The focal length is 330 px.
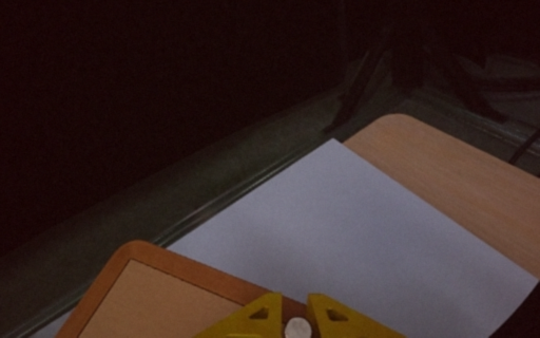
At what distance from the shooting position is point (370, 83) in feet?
4.52

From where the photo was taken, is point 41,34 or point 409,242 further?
point 41,34

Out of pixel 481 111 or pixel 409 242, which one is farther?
pixel 481 111

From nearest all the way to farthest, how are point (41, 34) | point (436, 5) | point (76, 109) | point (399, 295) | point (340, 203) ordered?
point (399, 295)
point (340, 203)
point (41, 34)
point (76, 109)
point (436, 5)

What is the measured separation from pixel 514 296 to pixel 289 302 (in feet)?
0.51

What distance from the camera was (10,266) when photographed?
1195 millimetres

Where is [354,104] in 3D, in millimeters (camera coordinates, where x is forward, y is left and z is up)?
(1161, -298, 228)

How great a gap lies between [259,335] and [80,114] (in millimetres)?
992

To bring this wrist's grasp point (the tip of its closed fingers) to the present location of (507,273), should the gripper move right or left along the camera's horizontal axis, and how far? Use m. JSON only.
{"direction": "right", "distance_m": 0.140}

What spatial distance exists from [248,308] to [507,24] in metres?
1.45

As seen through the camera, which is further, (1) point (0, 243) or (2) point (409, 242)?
(1) point (0, 243)

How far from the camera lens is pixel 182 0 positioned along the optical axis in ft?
2.79

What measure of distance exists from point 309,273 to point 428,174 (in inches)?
5.63

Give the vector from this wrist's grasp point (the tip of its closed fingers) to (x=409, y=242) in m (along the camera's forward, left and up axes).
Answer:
(0.130, -0.092, -0.010)

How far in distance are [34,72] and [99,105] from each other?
0.16 m

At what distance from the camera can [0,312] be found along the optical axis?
3.484 feet

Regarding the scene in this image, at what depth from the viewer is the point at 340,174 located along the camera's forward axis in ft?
0.97

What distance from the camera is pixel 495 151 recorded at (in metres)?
0.98

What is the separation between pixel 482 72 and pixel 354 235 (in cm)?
130.0

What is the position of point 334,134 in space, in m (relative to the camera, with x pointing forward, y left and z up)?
(1.163, -0.228, 0.121)

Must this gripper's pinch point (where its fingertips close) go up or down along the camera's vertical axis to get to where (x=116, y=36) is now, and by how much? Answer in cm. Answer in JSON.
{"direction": "up", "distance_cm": 37.8}

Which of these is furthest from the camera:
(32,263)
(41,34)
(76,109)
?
(32,263)

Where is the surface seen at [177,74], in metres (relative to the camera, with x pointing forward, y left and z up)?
(0.965, 0.270, 0.276)

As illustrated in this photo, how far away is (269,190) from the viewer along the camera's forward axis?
12.08 inches

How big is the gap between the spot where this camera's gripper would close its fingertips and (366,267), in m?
0.14

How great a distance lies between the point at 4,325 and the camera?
1.02m

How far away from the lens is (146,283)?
134 millimetres
